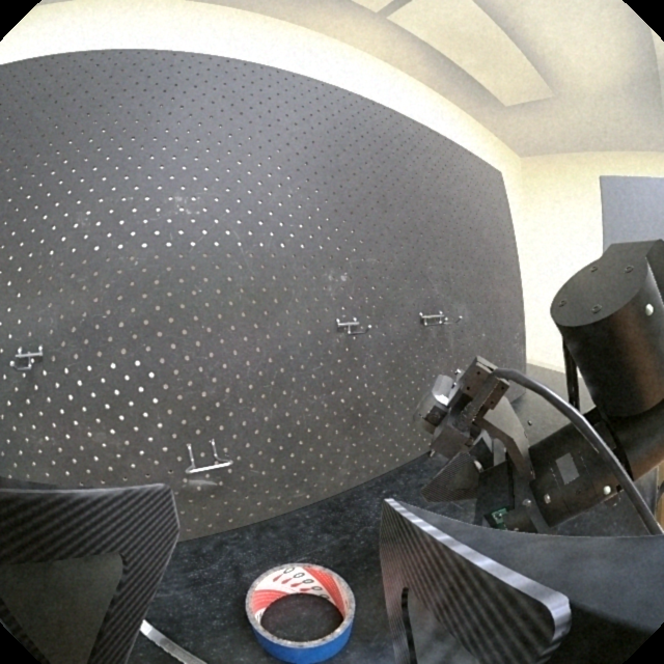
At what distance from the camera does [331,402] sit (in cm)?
36.2

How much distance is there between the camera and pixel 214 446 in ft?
0.918

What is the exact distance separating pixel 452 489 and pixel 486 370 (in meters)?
0.155

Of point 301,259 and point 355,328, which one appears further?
point 355,328

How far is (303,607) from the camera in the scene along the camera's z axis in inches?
7.66

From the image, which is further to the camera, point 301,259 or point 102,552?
point 301,259

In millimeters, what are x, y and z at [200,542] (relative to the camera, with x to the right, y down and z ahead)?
(-145, 233, 259)

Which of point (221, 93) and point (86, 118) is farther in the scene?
point (221, 93)

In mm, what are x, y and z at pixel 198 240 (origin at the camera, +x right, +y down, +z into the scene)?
(-136, -93, 280)

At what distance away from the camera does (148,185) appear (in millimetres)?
248

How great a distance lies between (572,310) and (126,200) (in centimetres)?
36.0

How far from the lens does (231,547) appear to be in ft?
0.853

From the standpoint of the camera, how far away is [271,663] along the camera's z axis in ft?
0.435

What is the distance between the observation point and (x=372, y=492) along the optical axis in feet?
1.210

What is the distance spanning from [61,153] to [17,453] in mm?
310

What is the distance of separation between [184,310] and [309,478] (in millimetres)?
243

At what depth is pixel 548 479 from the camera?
121 mm
